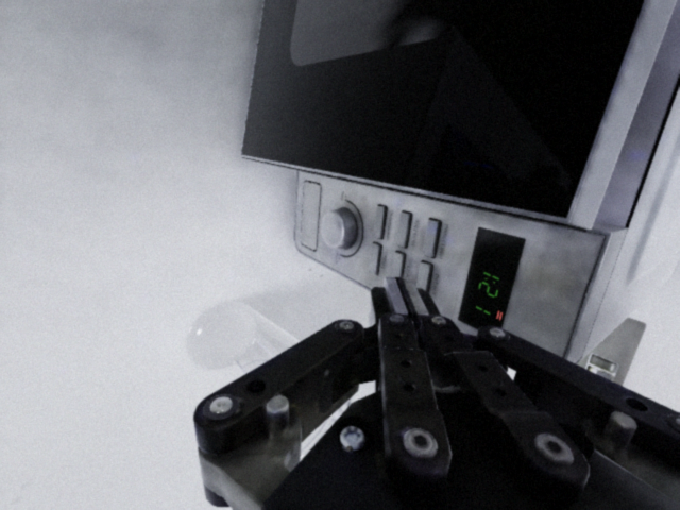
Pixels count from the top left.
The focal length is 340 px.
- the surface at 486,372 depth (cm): 8.9
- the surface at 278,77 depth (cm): 23.2
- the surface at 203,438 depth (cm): 7.5
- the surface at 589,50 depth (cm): 9.9
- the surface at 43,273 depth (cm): 23.0
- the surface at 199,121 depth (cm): 26.3
